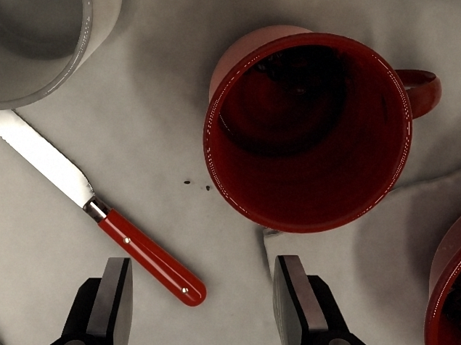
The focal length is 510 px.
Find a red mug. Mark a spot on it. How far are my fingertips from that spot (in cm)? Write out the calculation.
Where the fingertips would meet: at (202, 274), depth ~ 16.2 cm
Red mug: at (259, 145), depth ~ 30.7 cm
Ahead = object depth - fingertip depth = 30.7 - 16.2 = 14.5 cm
Right of the fingertips ~ 3.8 cm
Down from the fingertips ~ -3.3 cm
Total distance = sqrt(ahead**2 + right**2 + down**2) = sqrt(14.5**2 + 3.8**2 + (-3.3)**2) = 15.3 cm
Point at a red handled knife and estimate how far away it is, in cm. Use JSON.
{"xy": [1, 119], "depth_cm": 30.0}
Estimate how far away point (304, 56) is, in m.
0.281
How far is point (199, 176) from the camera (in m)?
0.315
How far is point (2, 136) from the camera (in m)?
0.302
